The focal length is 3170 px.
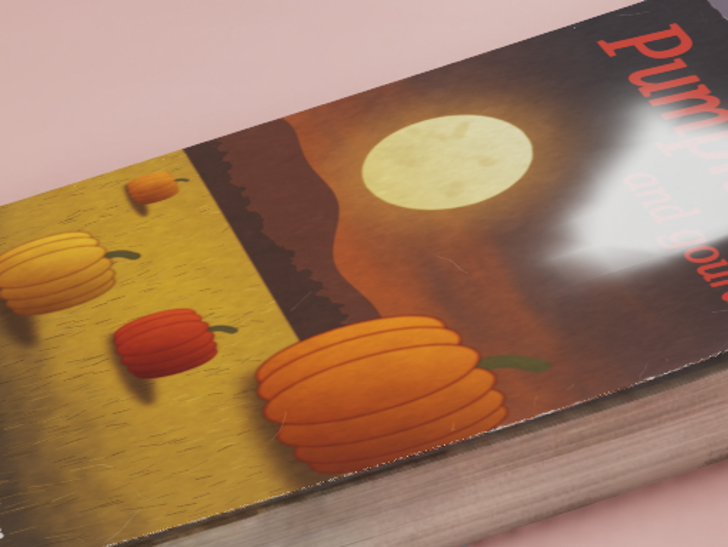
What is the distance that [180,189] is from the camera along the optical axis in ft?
2.09

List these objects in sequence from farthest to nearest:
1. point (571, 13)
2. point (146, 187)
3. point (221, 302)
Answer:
point (571, 13) > point (146, 187) > point (221, 302)

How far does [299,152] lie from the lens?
0.64 m

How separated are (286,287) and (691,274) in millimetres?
77

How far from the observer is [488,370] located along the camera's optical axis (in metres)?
0.57

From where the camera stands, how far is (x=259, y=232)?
0.62 meters

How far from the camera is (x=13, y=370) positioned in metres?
0.59

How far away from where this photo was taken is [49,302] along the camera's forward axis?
610 millimetres

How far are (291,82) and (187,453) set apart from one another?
149 mm

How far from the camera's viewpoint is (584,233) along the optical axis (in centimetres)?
60.5

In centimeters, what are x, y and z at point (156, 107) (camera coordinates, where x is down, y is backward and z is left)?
(-3.6, -68.7, 4.5)

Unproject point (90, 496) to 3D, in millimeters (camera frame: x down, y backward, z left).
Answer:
(39, -552, 48)

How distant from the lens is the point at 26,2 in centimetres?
72.9

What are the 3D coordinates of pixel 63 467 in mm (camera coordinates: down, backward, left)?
(34, -562, 53)

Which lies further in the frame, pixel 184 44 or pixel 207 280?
pixel 184 44

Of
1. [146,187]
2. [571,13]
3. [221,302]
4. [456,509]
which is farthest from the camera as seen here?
[571,13]

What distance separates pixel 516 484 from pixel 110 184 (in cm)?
12.8

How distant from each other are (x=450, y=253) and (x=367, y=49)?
0.336ft

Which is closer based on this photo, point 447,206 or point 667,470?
point 667,470

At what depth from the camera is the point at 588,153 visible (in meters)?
0.63

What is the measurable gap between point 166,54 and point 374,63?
0.05m

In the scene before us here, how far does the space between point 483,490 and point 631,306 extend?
4.9cm
